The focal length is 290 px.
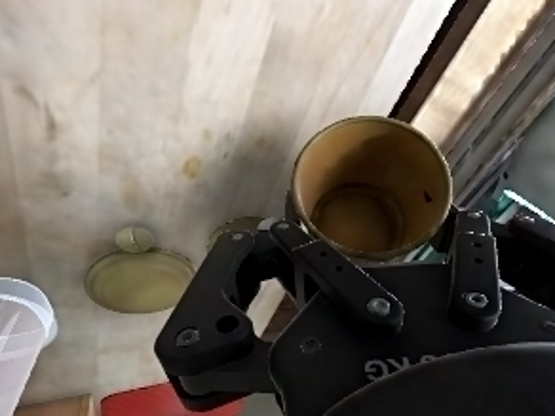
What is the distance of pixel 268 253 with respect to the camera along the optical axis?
0.114 m

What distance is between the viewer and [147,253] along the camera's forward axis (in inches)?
8.16

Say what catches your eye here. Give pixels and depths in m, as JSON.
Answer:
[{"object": "olive brown cup", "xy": [365, 202], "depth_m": 0.186}]

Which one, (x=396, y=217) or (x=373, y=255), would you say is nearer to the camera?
(x=373, y=255)

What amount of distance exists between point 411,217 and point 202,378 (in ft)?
0.439

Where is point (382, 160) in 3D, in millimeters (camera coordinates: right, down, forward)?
(60, -23, 161)

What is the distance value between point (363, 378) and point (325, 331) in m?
0.016

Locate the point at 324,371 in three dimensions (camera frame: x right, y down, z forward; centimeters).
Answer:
(1.1, 3.8, 6.0)

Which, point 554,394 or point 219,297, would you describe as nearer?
point 554,394

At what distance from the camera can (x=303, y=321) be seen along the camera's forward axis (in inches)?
2.92

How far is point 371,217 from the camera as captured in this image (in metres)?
0.180

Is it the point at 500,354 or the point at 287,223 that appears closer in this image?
the point at 500,354

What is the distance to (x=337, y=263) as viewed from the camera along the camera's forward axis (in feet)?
0.281

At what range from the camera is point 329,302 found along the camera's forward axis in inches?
3.11

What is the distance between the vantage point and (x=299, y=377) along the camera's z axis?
2.35 inches

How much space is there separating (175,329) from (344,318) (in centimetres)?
4.5

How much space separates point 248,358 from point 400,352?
39 millimetres

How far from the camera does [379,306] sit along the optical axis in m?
0.068
